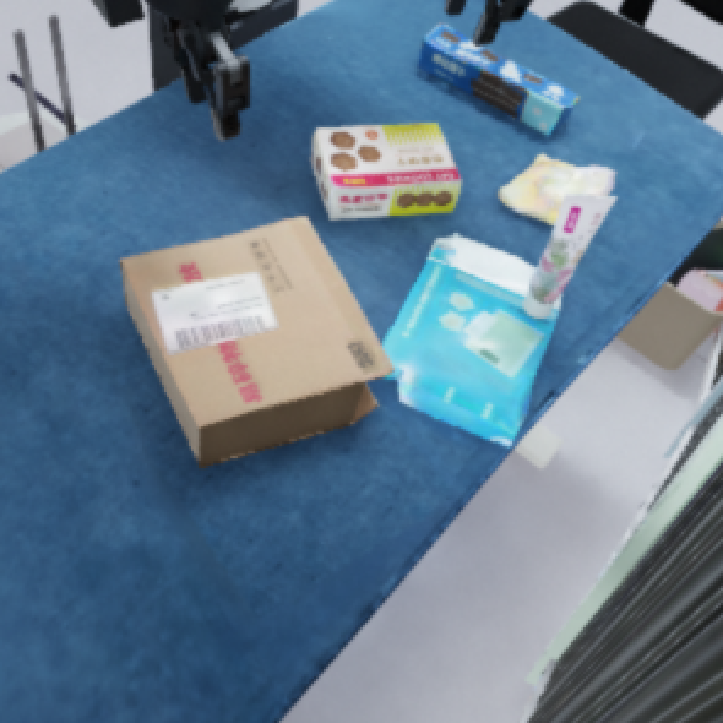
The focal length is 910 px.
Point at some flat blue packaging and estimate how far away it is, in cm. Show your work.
Location: (466, 334)
Edge pixels: (402, 305), (538, 364)
Size in pixels = √((538 - 402)² + (364 - 305)²) = 148 px
Physical size ≈ 15.8 cm
Distance from the camera = focal length · physical size / size in pixels = 910 · 15.8 / 148 = 97.1 cm
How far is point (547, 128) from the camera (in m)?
1.177
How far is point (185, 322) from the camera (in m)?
0.810
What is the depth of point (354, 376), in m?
0.818
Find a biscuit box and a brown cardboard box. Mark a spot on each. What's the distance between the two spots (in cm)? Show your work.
Biscuit box: pixel (410, 165), depth ≈ 103.1 cm
Brown cardboard box: pixel (273, 334), depth ≈ 82.3 cm
Gap in the image plane ≈ 23.5 cm
Depth gap = 103.1 - 82.3 = 20.8 cm
Total distance = √(gap in the image plane² + depth gap²) = √(23.5² + 20.8²) = 31.4 cm
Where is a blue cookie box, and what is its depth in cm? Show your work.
Location: (493, 82)
Edge pixels: (421, 41), (566, 117)
Size in pixels = √((566 - 421)² + (117 - 41)²) = 164 px
Physical size ≈ 21.2 cm
Distance from the camera = focal length · physical size / size in pixels = 910 · 21.2 / 164 = 117.6 cm
